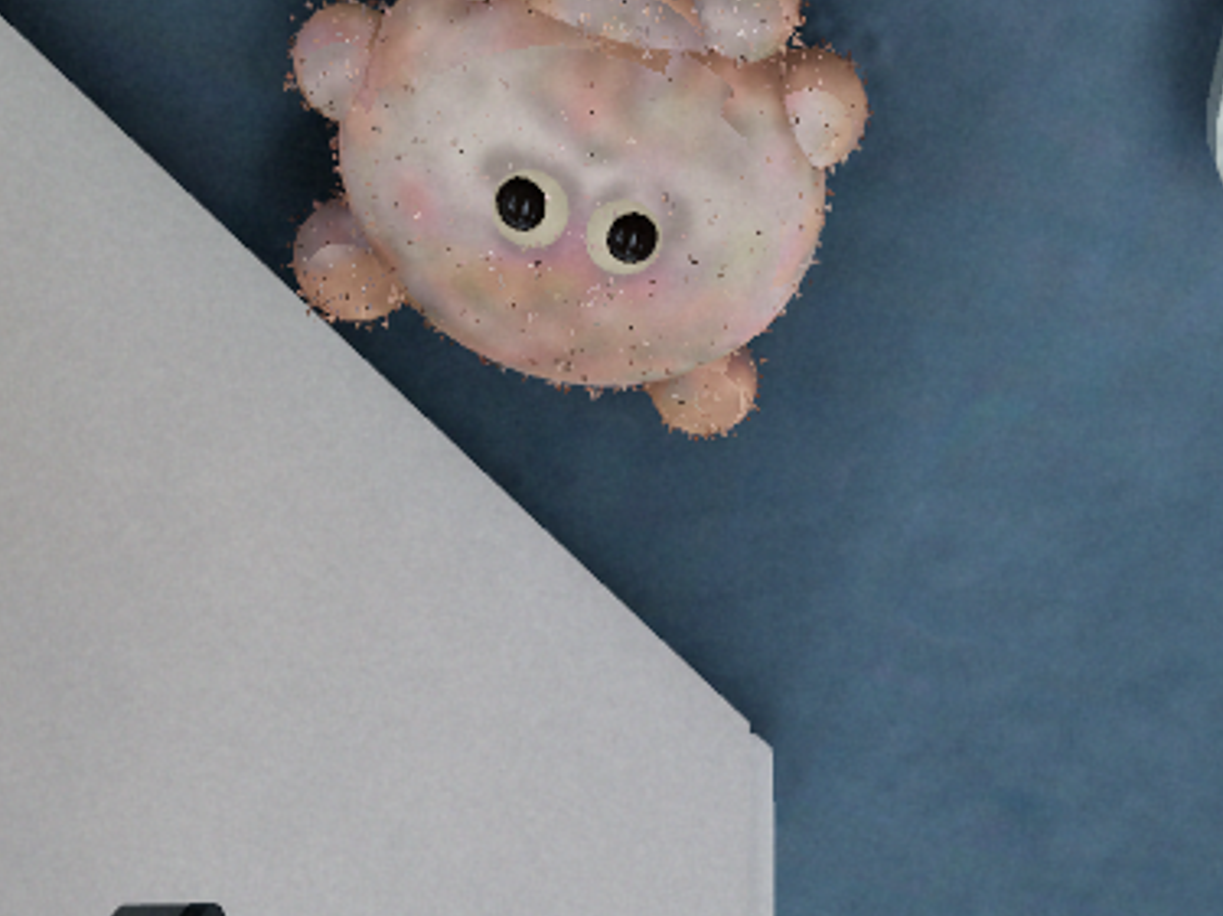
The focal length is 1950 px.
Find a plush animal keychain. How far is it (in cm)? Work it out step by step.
Location: (640, 210)
Endpoints: (290, 54), (821, 227)
Apparent size = sqrt((821 - 290)^2 + (227 - 54)^2) = 558 px
Physical size: about 7.3 cm
Distance from the camera = focal length * physical size / apparent size = 1950 * 7.3 / 558 = 25.5 cm
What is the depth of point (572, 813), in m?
0.306
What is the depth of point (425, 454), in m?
0.319
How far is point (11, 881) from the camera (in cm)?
20.7
